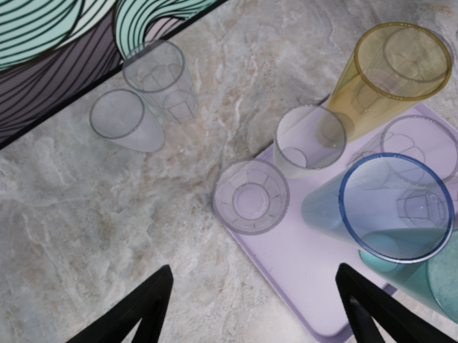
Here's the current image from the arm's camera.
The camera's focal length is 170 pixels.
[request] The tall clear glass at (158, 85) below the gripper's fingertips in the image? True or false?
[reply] False.
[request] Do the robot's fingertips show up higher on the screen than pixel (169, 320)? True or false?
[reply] True.
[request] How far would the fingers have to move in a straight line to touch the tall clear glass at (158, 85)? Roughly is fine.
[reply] 0.32 m.
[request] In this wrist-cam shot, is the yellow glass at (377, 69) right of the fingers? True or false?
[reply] True.
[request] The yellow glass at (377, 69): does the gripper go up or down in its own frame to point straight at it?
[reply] Up.
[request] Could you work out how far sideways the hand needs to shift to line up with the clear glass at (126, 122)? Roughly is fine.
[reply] Left 0.20 m.
